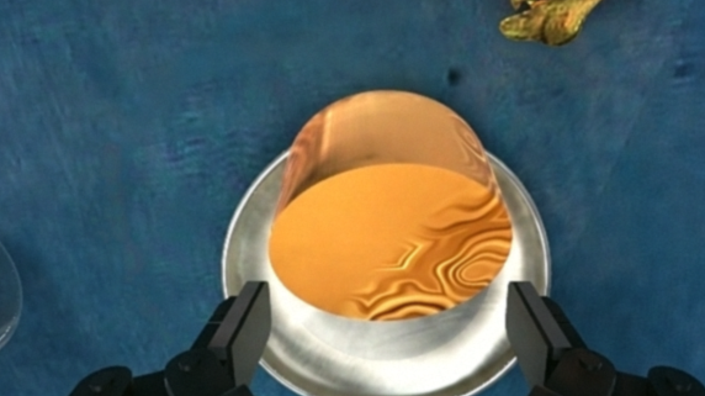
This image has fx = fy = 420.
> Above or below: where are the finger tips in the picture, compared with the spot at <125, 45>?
In the picture, the finger tips are below the spot at <125, 45>.
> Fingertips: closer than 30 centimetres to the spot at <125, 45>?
yes
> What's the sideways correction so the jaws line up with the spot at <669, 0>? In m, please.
My estimate is 0.110 metres right.
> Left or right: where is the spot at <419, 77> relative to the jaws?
It's right for the spot at <419, 77>.
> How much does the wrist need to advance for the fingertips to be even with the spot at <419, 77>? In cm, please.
3.3 centimetres forward.
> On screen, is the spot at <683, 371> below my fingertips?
Yes.
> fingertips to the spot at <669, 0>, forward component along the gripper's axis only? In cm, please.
3.4 centimetres more.
